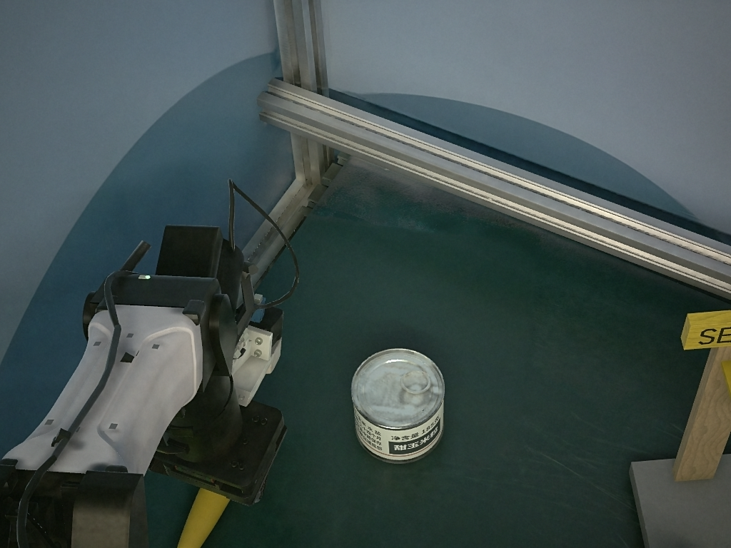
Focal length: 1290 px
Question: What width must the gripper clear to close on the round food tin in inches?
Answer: 2.8 in

